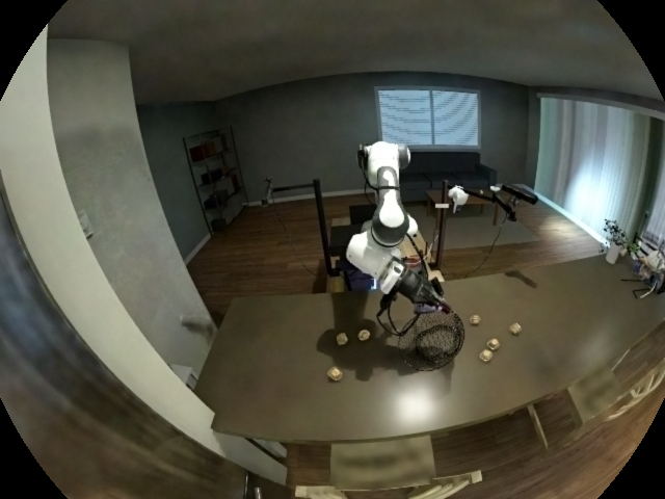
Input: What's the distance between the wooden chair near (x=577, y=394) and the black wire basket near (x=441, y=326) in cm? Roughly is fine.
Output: 88
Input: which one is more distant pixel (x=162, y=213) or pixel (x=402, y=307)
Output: pixel (x=162, y=213)
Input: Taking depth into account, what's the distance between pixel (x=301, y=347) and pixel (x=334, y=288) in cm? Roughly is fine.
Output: 58
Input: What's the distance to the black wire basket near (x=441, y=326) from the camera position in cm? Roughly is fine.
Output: 74
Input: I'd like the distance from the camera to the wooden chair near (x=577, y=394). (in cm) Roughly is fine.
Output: 61
